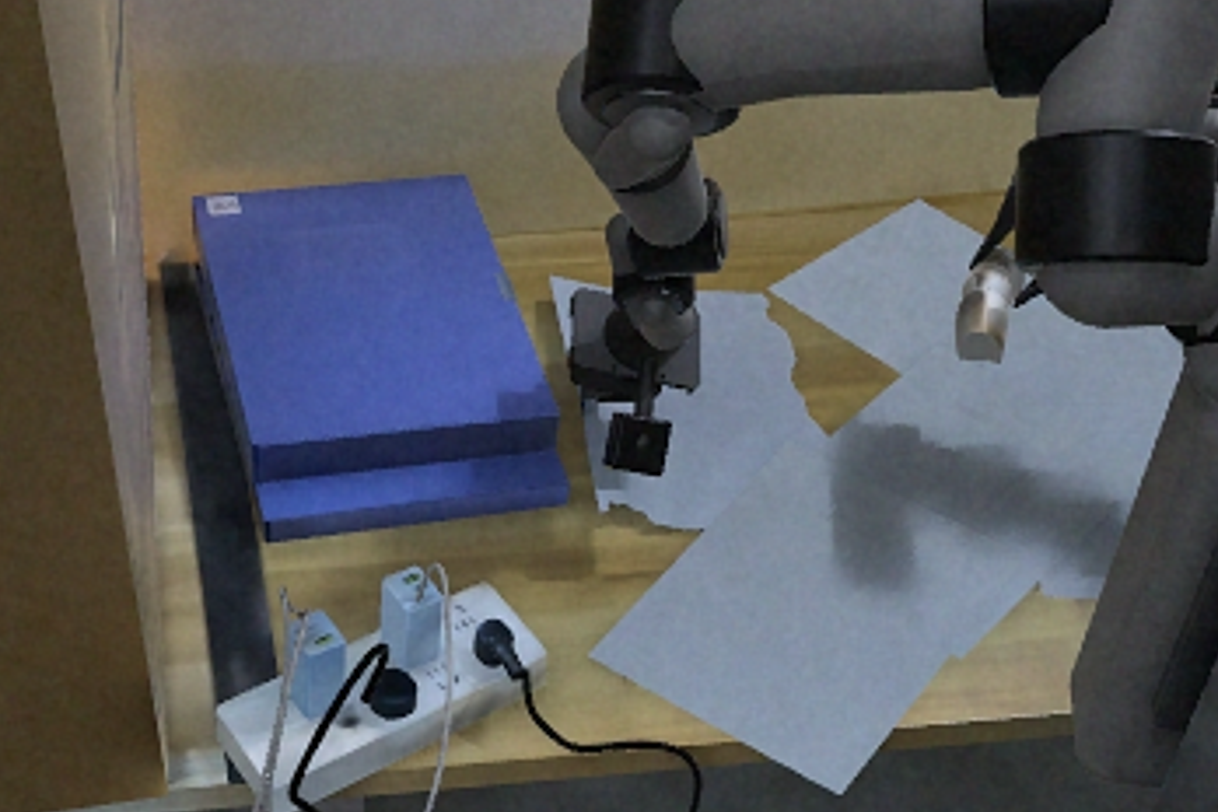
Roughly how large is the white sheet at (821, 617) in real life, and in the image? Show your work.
Real size ~ 21.3 cm
Edges: (704, 528), (920, 693)
Size in the image = sqrt((920 - 704)**2 + (693 - 528)**2) = 272 px
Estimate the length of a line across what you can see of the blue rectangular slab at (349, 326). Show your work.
Real size ~ 24.0 cm
Edges: (217, 341), (517, 308)
Size in the image = sqrt((517 - 217)**2 + (341 - 308)**2) = 302 px
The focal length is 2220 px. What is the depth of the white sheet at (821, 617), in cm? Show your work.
Distance from the camera = focal length * real size / size in the image = 2220 * 21.3 / 272 = 173.8 cm
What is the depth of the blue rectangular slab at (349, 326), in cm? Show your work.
Distance from the camera = focal length * real size / size in the image = 2220 * 24.0 / 302 = 176.4 cm
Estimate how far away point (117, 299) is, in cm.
134.4
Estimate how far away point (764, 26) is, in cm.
114.3
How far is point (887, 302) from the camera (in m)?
1.917
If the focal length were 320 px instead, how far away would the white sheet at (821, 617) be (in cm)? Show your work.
Distance from the camera = focal length * real size / size in the image = 320 * 21.3 / 272 = 25.1 cm
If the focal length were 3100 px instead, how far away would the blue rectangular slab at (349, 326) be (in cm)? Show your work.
Distance from the camera = focal length * real size / size in the image = 3100 * 24.0 / 302 = 246.4 cm
